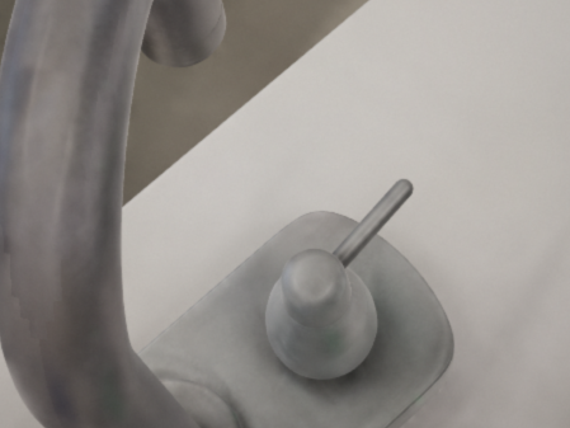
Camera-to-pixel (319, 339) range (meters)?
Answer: 0.267 m
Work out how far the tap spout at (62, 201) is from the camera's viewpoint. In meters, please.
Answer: 0.163 m
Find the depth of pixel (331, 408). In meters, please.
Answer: 0.292 m
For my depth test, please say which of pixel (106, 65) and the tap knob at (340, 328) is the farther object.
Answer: the tap knob at (340, 328)
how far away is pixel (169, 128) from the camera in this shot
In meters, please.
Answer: 1.312 m
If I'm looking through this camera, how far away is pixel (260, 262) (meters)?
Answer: 0.306 m
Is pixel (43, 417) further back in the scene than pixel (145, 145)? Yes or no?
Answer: no
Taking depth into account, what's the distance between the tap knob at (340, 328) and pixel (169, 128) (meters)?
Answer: 1.062 m
